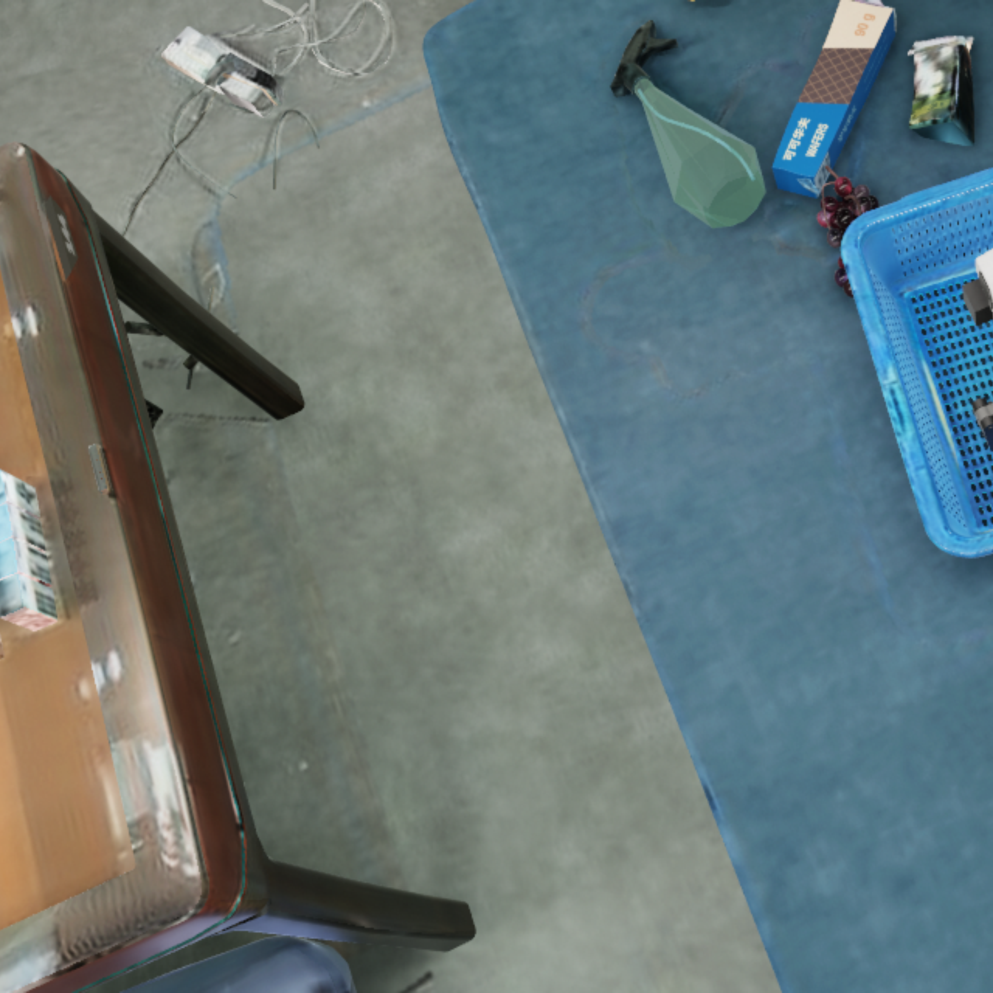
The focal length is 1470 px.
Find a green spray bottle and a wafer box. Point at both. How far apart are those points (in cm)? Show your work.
Green spray bottle: pixel (711, 159), depth ~ 144.4 cm
Wafer box: pixel (840, 65), depth ~ 149.2 cm
Gap across the image ~ 16.9 cm
Depth gap = 149.2 - 144.4 = 4.8 cm
Straight-line distance = sqrt(gap across the image**2 + depth gap**2) = sqrt(16.9**2 + 4.8**2) = 17.6 cm
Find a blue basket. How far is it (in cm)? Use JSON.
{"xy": [911, 365], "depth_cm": 138.8}
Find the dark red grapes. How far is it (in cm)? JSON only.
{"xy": [855, 205], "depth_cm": 144.4}
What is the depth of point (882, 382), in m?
1.310
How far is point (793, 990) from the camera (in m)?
1.252
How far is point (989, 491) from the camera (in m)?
1.349
